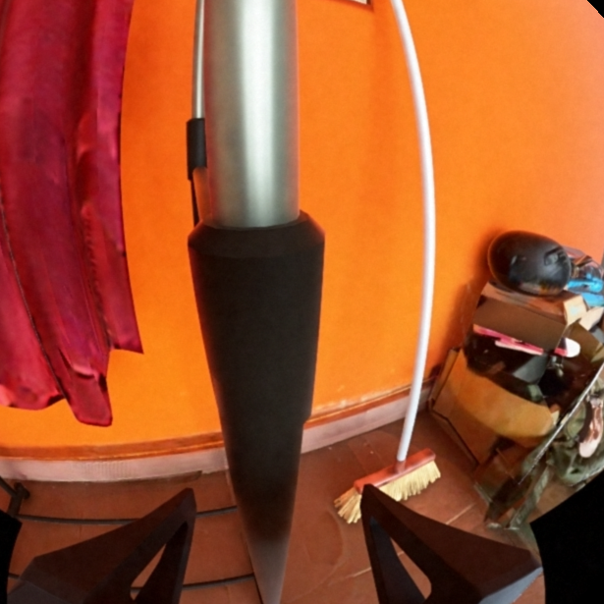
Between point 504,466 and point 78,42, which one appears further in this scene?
point 504,466

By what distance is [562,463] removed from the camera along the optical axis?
0.42 meters

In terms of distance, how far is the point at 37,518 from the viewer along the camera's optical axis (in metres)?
0.36

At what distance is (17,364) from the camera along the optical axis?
247 millimetres

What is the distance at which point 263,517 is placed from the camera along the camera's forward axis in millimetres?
82

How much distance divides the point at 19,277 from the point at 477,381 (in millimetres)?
921

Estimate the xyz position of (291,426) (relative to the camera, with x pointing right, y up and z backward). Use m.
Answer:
(-0.002, -0.029, -0.064)

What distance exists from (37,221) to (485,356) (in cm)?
90.1

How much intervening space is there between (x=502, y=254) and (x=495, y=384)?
318 mm

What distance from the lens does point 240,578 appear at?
1.254 ft

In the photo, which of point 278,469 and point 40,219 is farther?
point 40,219

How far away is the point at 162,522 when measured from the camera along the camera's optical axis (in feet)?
0.21

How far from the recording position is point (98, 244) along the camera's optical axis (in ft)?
0.76

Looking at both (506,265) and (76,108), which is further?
(506,265)

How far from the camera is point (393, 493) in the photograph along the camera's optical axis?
56.8 centimetres

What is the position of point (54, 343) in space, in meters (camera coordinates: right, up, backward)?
(-0.273, -0.049, -0.244)

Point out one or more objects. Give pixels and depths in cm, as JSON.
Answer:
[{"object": "open carton", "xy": [489, 411], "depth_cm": 62.2}, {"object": "black helmet", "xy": [511, 253], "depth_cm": 59.4}, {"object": "pole", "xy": [250, 6], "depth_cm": 2.7}, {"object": "broom", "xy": [414, 472], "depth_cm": 58.4}, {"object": "olive rucksack", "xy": [570, 451], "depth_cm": 41.7}]

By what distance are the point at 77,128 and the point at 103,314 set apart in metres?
0.20
